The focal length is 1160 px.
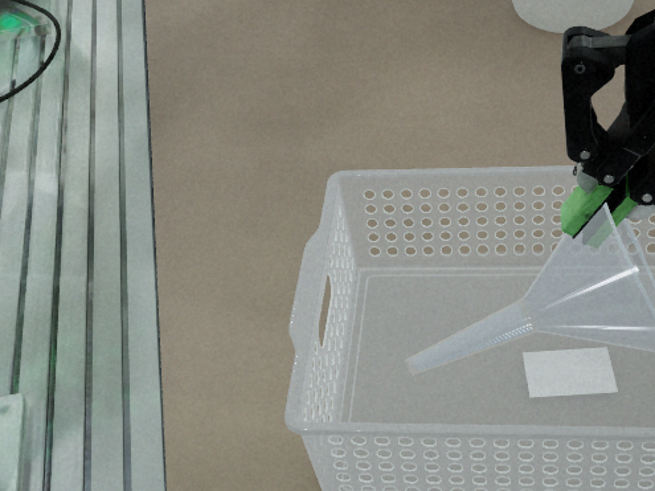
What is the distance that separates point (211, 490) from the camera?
0.65 meters

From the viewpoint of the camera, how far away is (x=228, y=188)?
85.4cm

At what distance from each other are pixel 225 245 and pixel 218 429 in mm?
166

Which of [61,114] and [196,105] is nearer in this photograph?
[196,105]

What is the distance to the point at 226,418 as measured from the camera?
686 millimetres

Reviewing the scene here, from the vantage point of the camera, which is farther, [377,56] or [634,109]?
[377,56]

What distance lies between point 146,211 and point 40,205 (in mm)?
107

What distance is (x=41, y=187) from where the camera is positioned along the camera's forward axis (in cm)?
111.6

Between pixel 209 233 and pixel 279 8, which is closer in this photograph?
pixel 209 233

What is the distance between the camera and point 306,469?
2.136 feet

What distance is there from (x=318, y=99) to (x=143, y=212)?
0.23 metres

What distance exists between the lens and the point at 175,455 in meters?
0.67

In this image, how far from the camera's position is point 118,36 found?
132.9 cm

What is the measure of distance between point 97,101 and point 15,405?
0.44m

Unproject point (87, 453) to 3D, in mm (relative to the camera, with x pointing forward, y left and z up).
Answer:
(862, 179, -155)

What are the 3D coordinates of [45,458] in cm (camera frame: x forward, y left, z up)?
(86.2, 21.0, -15.9)

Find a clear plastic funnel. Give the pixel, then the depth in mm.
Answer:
(618, 299), 563 mm

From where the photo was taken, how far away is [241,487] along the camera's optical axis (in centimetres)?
64.7
